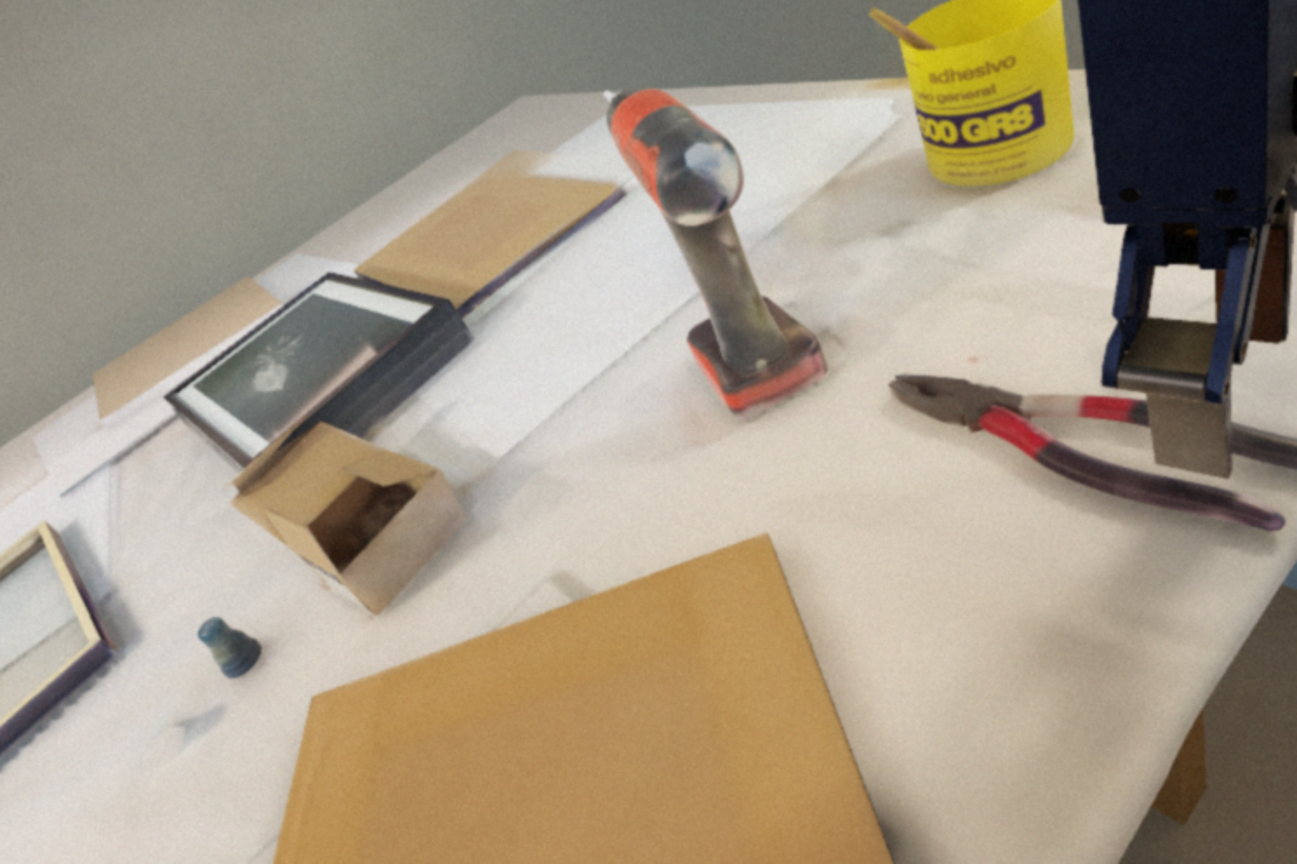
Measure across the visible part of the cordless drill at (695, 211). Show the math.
Actual span: about 20.0 cm
Opposite edges: (642, 88), (779, 401)
Apparent span = sqrt((779 - 642)^2 + (401 - 88)^2) = 342 px
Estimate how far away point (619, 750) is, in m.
0.35
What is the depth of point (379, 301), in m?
0.78
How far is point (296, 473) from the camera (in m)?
0.58
